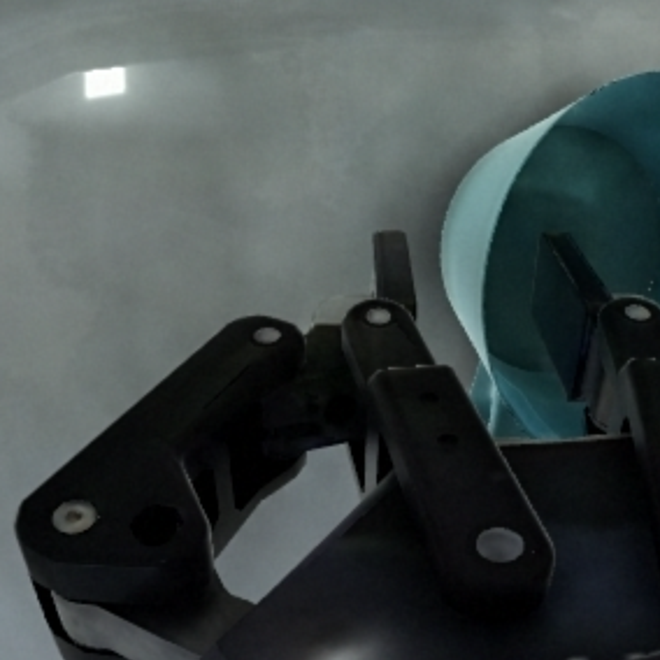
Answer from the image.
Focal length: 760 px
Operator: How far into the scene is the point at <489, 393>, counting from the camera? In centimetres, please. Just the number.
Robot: 17.8
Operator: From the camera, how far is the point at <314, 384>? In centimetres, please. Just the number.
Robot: 12.2
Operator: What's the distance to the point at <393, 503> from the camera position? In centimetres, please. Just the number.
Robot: 9.1
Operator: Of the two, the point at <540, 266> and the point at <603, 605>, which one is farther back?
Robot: point at <540, 266>
